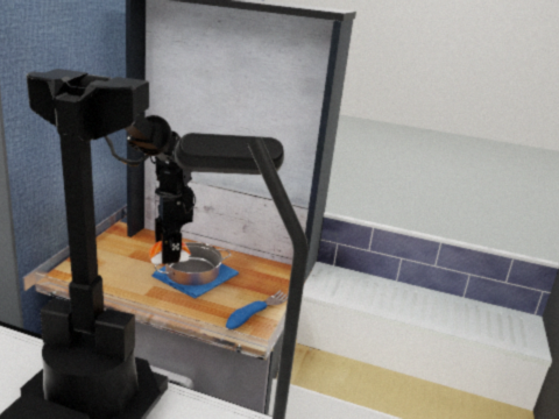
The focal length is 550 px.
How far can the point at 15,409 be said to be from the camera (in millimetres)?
575

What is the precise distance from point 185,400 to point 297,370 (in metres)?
0.263

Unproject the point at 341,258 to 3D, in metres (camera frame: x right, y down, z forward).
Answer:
(0.116, 0.093, 1.026)

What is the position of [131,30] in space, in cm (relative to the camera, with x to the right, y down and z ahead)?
(-24.8, -29.8, 90.6)

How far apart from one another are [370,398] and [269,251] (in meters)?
0.317

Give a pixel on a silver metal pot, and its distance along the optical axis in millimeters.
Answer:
[205, 260], 983 millimeters

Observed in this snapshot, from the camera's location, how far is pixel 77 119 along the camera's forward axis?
1.632ft

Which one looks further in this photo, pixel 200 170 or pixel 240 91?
pixel 240 91

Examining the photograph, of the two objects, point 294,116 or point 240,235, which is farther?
point 240,235

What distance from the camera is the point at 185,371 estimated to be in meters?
0.875

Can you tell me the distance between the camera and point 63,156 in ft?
1.697

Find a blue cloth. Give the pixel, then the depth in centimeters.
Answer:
(193, 290), 89.1 centimeters

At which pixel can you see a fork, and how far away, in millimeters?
[257, 306], 860 millimeters

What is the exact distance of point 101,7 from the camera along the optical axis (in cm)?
91.5

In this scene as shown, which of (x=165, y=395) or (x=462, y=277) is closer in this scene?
(x=165, y=395)

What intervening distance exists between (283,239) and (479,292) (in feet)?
1.168

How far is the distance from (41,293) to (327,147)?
535 millimetres

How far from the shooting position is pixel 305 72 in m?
0.888

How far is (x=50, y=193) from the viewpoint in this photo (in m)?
0.874

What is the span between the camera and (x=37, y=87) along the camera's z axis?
514 mm
